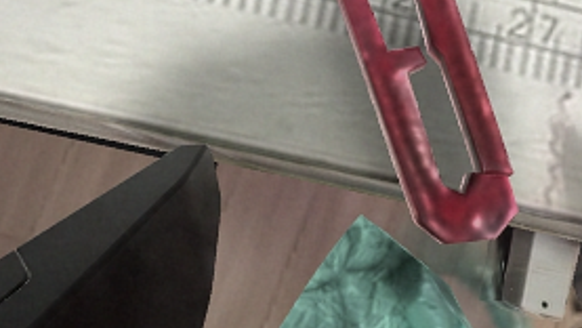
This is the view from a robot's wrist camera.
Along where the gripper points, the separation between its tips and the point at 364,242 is 0.36 m.
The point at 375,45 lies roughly 0.05 m from the fingertips.
